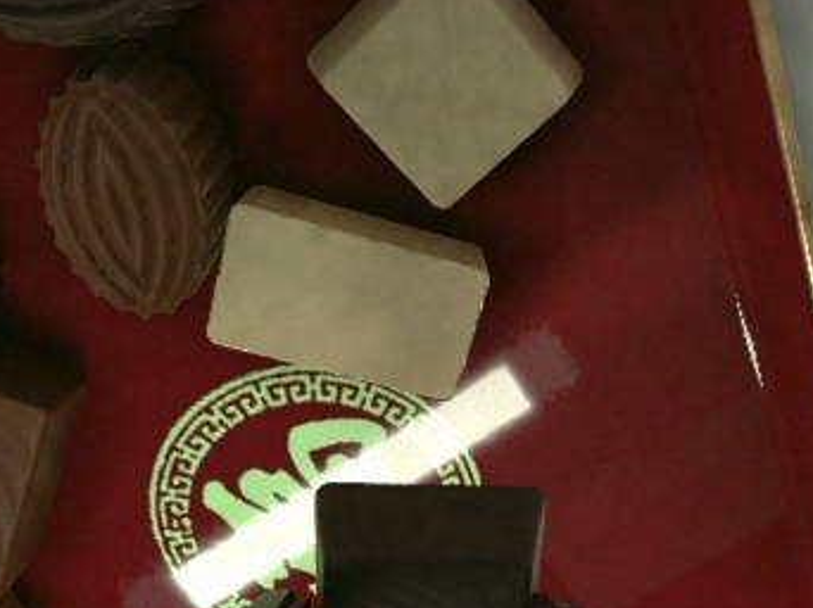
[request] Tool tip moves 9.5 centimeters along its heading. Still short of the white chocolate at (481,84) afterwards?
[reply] no
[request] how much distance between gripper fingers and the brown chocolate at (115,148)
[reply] approximately 6.8 centimeters
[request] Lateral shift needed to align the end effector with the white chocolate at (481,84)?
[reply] right 0.8 centimeters
